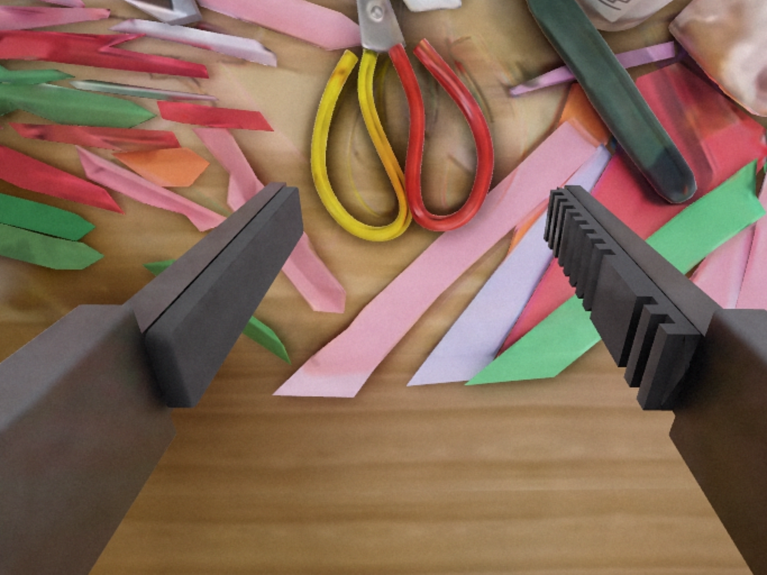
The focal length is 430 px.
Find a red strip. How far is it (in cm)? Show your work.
Pixel: (116, 143)
Edge pixels: (18, 133), (179, 143)
Apparent span = √((179 − 18)² + (143 − 133)²) = 161 px
Actual span ≈ 9.3 cm
Depth = focal length × actual span / apparent span = 430 × 9.3 / 161 = 24.8 cm
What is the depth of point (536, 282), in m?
0.253
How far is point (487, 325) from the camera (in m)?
0.254
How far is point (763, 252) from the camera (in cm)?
25.2
